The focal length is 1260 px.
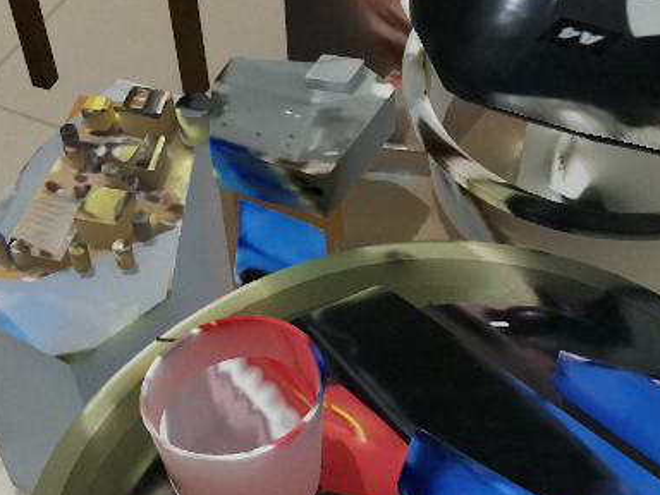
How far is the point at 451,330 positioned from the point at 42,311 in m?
0.26

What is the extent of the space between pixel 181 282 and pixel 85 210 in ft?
0.27

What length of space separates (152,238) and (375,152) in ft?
0.56

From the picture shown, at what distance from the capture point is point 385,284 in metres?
0.83

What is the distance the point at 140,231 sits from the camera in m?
0.82

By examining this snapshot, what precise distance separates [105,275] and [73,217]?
50 mm

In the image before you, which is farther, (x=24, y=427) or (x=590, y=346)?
(x=24, y=427)

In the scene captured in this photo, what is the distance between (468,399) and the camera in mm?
749

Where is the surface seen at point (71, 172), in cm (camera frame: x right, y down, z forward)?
(-17.8, -5.2, 87.2)

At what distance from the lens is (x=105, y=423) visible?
0.74 meters

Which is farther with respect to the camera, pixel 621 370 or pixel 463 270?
pixel 463 270

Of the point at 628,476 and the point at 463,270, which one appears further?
the point at 463,270

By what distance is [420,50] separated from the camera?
36.02 inches

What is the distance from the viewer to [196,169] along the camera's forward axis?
2.911 ft

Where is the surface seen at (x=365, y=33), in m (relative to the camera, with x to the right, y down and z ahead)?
(0.034, -0.208, 1.226)

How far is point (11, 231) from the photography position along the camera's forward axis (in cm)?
83.8

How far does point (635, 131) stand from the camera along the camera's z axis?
0.80m
